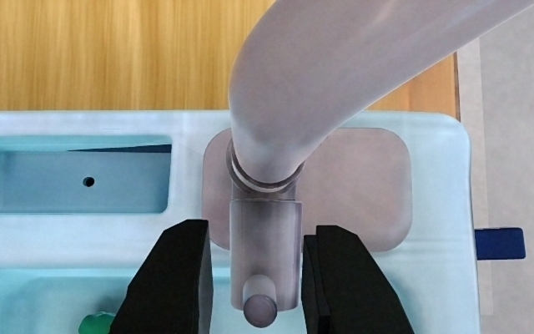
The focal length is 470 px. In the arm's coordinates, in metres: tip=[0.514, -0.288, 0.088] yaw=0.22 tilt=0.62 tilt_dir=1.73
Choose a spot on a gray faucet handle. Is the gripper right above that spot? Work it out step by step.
Gray faucet handle: pixel (269, 250)
Going straight down, the gripper lands at: (261, 260)
Gap right in the image ≈ 0.003 m
Gap up in the image ≈ 0.003 m
Image right, in the arm's axes = (cos(yaw), sin(yaw)) = (cos(0.22), sin(0.22)) = (0.976, 0.218)
Image up, in the arm's axes = (-sin(yaw), cos(yaw)) = (-0.218, 0.976)
Move = gap right × image right + gap up × image up = 0.003 × (0.976, 0.218) + 0.003 × (-0.218, 0.976) = (0.002, 0.004) m
New position = tip + move = (0.514, -0.288) + (0.002, 0.004) = (0.516, -0.284) m
Length of the move = √(0.002² + 0.004²) = 0.004 m
Lined up (within 0.02 m)? 0.004 < 0.02, so yes
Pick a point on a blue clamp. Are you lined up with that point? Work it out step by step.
Blue clamp: pixel (488, 239)
Going straight down, the gripper lands at: (261, 260)
Gap right in the image ≈ 0.124 m
Gap up in the image ≈ 0.003 m
Image right, in the arm's axes = (cos(yaw), sin(yaw)) = (cos(0.22), sin(0.22)) = (0.976, 0.218)
Image up, in the arm's axes = (-sin(yaw), cos(yaw)) = (-0.218, 0.976)
Move = gap right × image right + gap up × image up = 0.124 × (0.976, 0.218) + 0.003 × (-0.218, 0.976) = (0.120, 0.030) m
New position = tip + move = (0.514, -0.288) + (0.120, 0.030) = (0.634, -0.258) m
Length of the move = √(0.120² + 0.030²) = 0.124 m
Lined up (within 0.02 m)? 0.124 ≥ 0.02, so no
